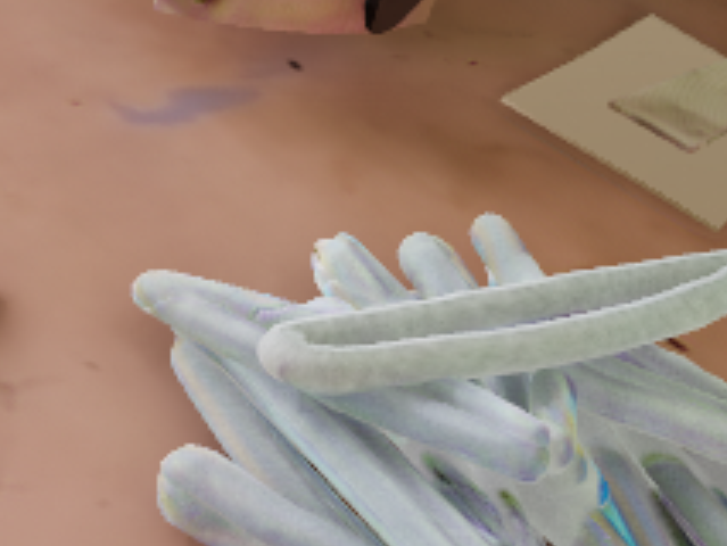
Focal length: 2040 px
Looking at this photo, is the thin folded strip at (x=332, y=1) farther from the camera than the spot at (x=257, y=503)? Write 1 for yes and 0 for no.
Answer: 1
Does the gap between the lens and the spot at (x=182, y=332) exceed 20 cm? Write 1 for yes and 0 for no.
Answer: 1
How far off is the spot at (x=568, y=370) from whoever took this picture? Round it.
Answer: 33 cm
